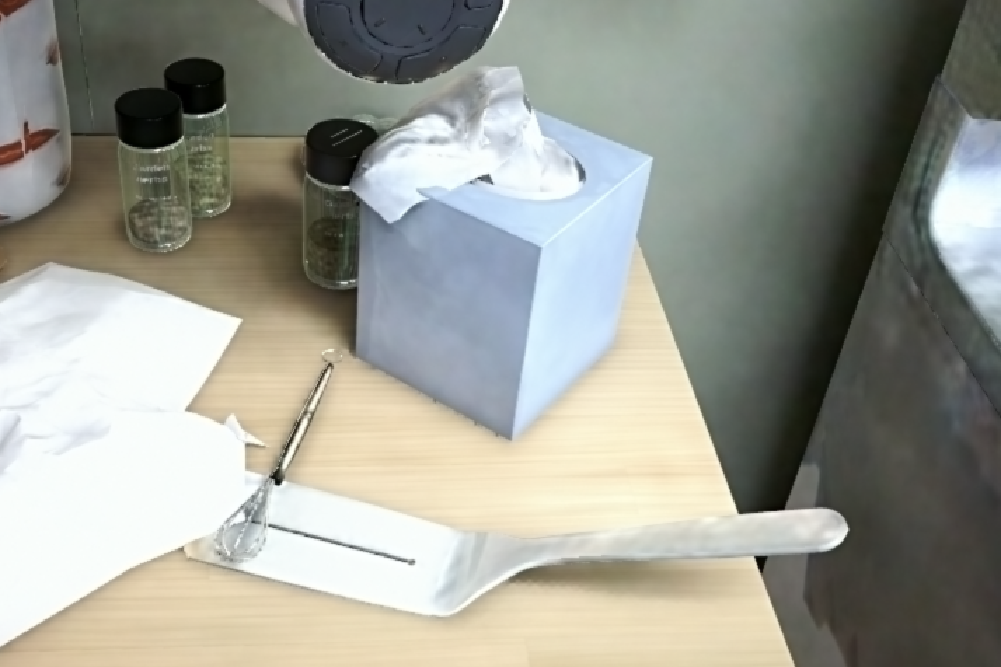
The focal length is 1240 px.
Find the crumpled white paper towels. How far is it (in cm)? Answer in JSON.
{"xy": [80, 379], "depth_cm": 63.5}
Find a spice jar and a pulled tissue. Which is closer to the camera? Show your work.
Spice jar: pixel (161, 177), depth ≈ 76.1 cm
Pulled tissue: pixel (439, 132), depth ≈ 67.1 cm
Compare the depths: 67.1 < 76.1
Answer: pulled tissue
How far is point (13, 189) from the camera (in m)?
0.794
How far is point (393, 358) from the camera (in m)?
0.709
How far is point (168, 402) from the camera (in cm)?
67.3
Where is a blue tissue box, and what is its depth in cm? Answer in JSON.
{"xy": [533, 311], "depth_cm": 62.5}
